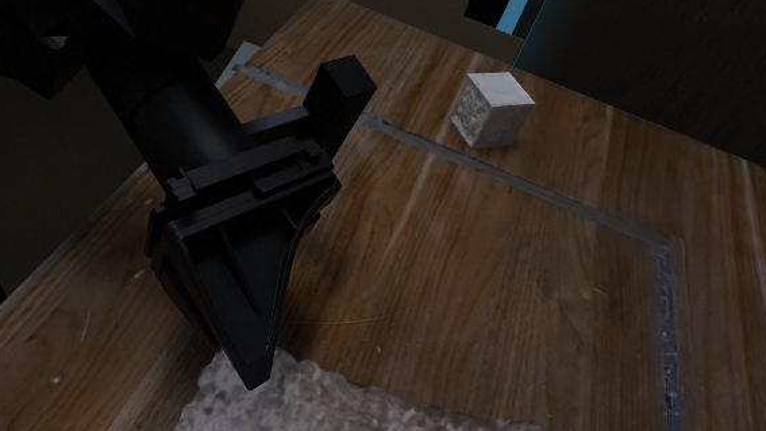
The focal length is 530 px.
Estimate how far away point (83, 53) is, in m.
0.296
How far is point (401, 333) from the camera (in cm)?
39.5
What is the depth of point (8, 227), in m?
1.406
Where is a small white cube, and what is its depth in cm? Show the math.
Position in the image: (499, 119)
Edges: (468, 146), (510, 73)
Size in the image = sqrt((510 - 468)**2 + (146 - 73)**2) = 84 px
Physical size ~ 8.5 cm
Distance from the camera = focal length * physical size / size in the image = 530 * 8.5 / 84 = 53.6 cm
